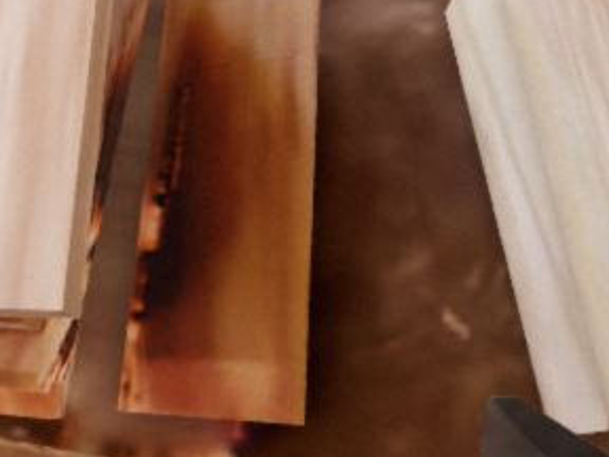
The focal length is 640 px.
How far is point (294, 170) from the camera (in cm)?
27.6
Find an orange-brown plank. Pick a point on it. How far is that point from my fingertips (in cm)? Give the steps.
Where the fingertips would meet: pixel (190, 426), depth ≈ 9.5 cm
Orange-brown plank: pixel (229, 295), depth ≈ 26.0 cm
Ahead = object depth − fingertip depth = 26.0 − 9.5 = 16.5 cm
Right of the fingertips ≈ 0.4 cm
Down from the fingertips ≈ 0.6 cm
Total distance = √(ahead² + right² + down²) = √(16.5² + 0.4² + 0.6²) = 16.5 cm
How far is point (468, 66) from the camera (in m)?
0.299
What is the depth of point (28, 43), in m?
0.185
